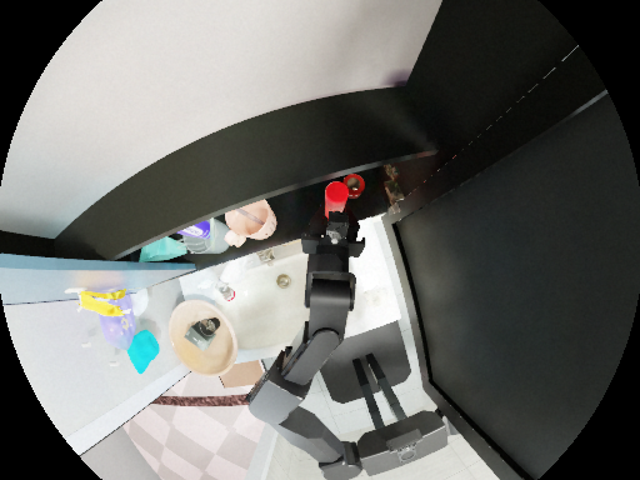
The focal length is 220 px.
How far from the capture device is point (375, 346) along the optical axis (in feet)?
4.414

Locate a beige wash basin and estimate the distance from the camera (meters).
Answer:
(228, 349), 0.755 meters

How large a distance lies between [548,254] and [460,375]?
26.3cm

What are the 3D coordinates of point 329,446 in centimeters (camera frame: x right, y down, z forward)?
(2.5, 54.1, 40.6)

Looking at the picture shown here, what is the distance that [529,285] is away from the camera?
0.126 metres

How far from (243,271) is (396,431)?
0.674 metres

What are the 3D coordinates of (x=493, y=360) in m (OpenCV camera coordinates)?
(0.204, 0.142, 0.179)

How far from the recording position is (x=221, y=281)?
0.553 metres

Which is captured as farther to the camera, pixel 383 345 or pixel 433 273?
pixel 383 345

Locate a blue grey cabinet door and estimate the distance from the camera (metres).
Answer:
[88,269], 0.173 metres

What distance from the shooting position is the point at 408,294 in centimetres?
42.2

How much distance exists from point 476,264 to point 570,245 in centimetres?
12.2

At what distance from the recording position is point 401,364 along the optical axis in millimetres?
1327

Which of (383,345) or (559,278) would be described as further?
(383,345)

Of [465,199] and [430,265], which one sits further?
[430,265]

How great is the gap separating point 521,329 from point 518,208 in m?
0.113

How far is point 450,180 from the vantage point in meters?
0.198

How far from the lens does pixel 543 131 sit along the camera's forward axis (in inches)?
2.96

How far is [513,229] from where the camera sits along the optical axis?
0.138 m
